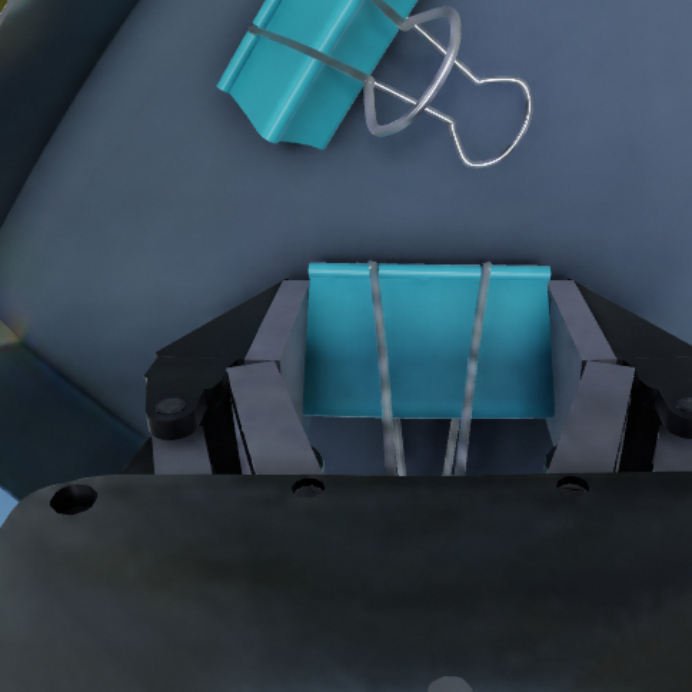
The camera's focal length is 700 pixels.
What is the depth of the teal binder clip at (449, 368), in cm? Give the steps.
True span ≈ 4.9 cm
Edges: (304, 368), (551, 368)
Span in pixels = 551 - 304 = 247 px
Distance from the camera = focal length × true span / span in pixels = 700 × 4.9 / 247 = 13.9 cm
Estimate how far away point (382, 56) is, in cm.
14.0
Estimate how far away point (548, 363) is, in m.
0.14
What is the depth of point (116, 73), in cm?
14.1
